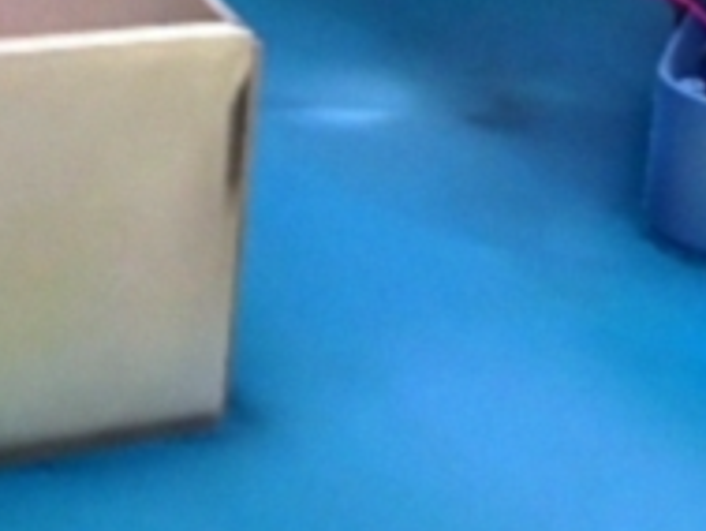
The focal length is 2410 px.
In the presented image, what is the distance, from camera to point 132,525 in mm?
389

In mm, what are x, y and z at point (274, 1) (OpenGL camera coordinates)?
(-20, 67, -610)

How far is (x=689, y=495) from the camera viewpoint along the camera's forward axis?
0.41m

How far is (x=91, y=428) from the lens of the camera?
0.40 meters

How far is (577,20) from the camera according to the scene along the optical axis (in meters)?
0.61

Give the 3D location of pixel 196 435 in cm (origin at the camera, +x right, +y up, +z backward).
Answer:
(-2.7, -2.9, -41.5)

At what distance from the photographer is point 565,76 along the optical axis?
57.9 cm

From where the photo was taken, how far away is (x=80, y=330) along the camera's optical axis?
39.6 centimetres

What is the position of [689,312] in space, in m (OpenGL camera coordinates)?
(0.066, -0.009, -0.471)

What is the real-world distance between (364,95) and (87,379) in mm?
175

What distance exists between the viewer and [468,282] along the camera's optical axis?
1.560 feet

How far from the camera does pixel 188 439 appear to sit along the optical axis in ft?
1.36

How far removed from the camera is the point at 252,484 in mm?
402
